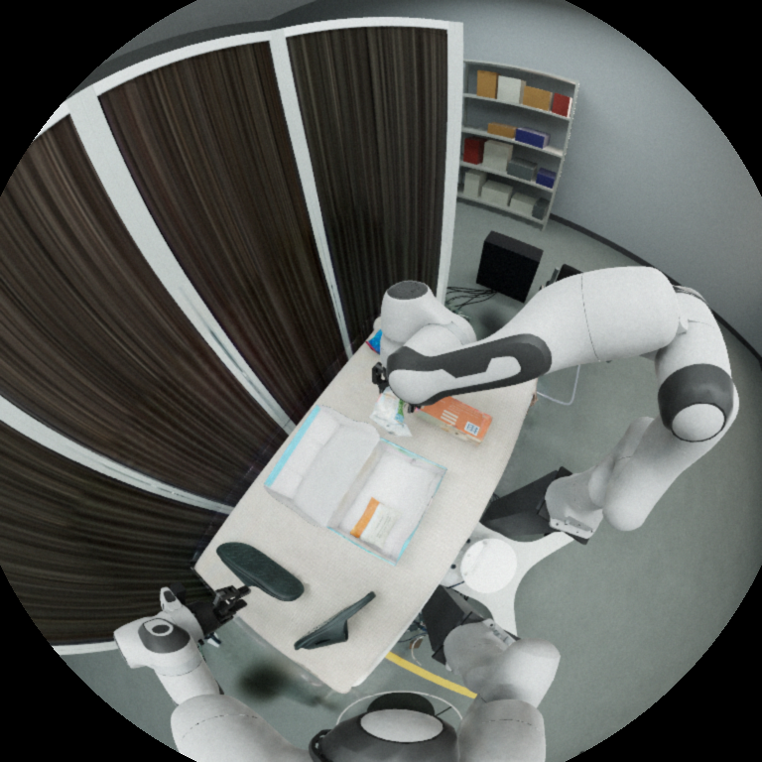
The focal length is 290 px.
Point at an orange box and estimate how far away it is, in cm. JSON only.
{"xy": [451, 416], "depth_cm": 82.1}
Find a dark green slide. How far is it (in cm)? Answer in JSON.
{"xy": [272, 574], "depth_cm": 61.6}
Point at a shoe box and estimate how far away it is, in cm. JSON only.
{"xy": [349, 467], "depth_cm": 73.8}
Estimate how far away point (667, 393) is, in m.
0.201
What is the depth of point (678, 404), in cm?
18.3
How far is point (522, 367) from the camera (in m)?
0.305
